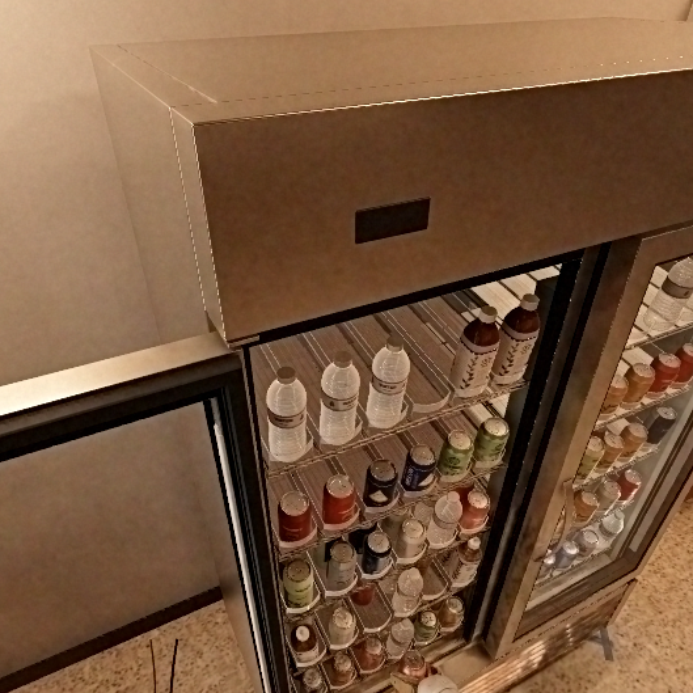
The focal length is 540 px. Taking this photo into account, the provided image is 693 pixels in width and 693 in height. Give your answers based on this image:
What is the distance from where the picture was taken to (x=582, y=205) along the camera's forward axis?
0.773 meters

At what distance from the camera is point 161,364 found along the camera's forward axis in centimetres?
58.9

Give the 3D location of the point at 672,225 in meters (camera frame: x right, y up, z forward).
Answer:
(0.546, 0.199, 0.929)

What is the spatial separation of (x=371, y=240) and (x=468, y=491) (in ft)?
3.030

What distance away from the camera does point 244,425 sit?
2.120 feet

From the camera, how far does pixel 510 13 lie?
1.586 m

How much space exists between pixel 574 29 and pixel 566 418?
2.793ft

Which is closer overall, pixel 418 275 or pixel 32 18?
pixel 418 275

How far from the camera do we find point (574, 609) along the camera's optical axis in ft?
5.815

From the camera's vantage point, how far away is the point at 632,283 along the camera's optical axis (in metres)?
0.932

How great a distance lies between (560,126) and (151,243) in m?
0.690

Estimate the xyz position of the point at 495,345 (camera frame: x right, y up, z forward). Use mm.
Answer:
(271, 0, 988)

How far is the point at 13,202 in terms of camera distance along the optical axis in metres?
1.224

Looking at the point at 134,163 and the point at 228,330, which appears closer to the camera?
the point at 228,330

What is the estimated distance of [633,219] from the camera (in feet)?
2.770

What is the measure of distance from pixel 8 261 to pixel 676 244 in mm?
1407

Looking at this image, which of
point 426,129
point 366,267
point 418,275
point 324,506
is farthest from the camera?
point 324,506

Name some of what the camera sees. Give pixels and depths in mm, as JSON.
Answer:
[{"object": "tea bottle", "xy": [520, 320], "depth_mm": 1009}, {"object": "fridge door", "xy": [638, 440], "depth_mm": 1301}, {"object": "red can", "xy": [296, 528], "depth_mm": 1009}, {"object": "pale green can", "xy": [301, 596], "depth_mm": 1138}]
